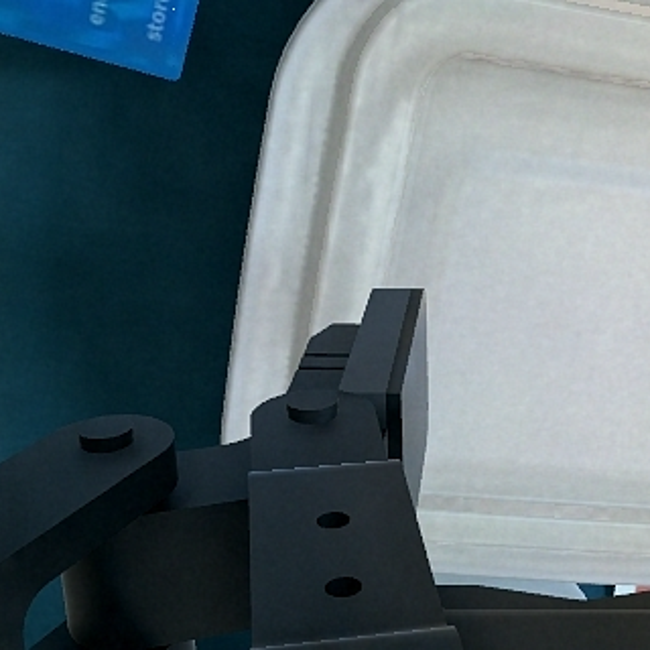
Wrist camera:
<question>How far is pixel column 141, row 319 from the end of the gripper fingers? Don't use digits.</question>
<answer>one hundred fifty-six millimetres</answer>
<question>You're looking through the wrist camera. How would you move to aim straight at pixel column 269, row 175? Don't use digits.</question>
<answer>forty-seven millimetres to the left, nine millimetres up</answer>
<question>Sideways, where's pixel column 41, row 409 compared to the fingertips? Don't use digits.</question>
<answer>one hundred thirteen millimetres to the left</answer>
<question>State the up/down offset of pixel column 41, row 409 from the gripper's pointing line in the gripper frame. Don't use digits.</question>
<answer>fifty-eight millimetres down</answer>
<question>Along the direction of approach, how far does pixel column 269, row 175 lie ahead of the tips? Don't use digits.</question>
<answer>seventy-four millimetres</answer>
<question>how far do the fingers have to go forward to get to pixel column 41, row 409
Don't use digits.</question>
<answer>one hundred eighteen millimetres</answer>
